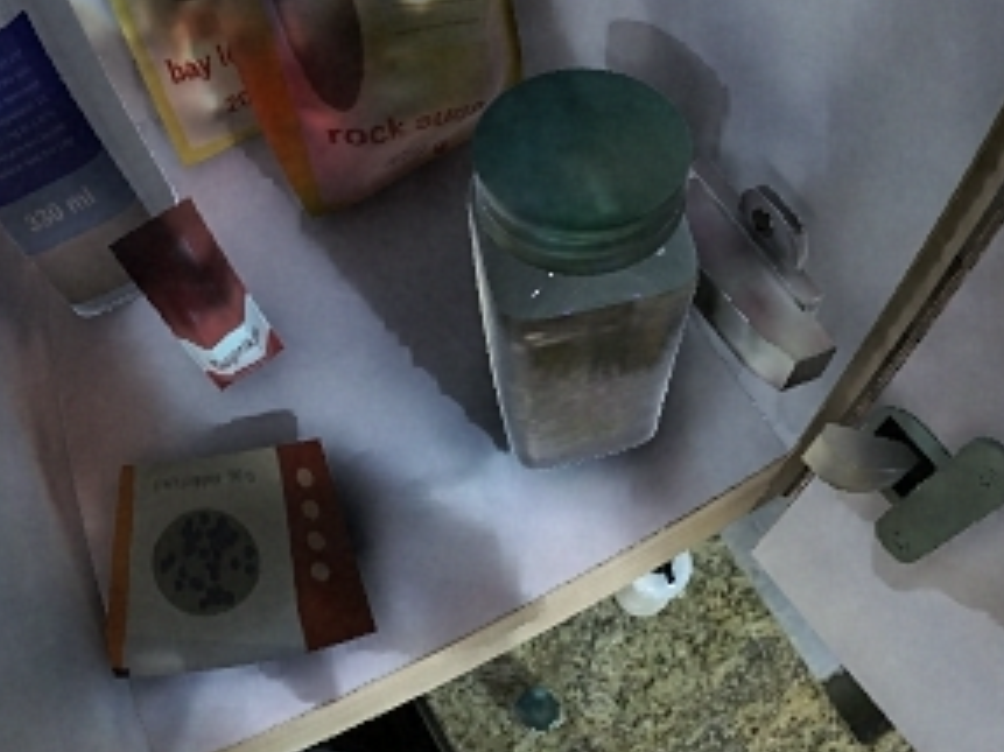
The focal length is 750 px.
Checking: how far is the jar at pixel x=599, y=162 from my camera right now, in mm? 137
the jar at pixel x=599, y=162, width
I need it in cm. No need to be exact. 5
